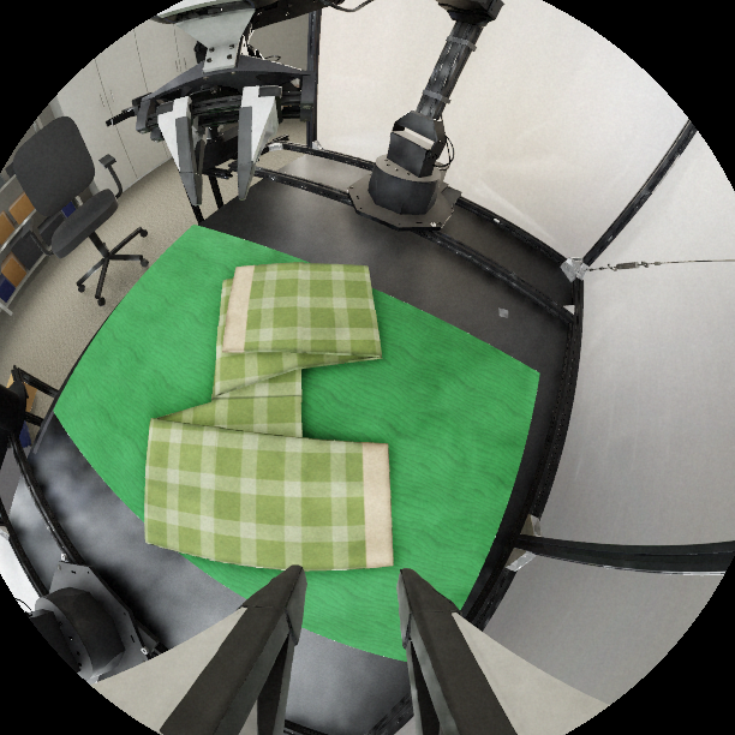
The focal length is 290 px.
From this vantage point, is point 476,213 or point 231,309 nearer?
point 231,309

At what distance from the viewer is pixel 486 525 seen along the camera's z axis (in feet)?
0.775

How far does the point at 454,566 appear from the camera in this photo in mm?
218

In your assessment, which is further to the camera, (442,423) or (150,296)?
(150,296)

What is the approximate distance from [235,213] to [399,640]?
71.8cm

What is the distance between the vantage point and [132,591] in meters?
0.205

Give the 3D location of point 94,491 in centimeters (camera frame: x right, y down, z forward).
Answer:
(-40.0, 18.0, 25.1)

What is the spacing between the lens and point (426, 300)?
1.415 ft

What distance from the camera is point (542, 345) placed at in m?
0.426

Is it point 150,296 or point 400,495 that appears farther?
point 150,296

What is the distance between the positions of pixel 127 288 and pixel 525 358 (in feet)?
6.330

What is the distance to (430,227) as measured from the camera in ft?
1.530

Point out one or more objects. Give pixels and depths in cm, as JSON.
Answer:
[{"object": "green plaid cloth", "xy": [243, 497], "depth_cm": 21.4}, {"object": "board", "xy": [479, 431], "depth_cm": 27.5}]

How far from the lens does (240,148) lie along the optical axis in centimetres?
15.7

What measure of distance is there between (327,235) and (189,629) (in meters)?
0.651

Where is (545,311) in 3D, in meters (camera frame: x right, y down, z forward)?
(0.337, -0.107, 0.460)

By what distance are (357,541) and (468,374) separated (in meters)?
0.205

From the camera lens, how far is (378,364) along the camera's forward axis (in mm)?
294
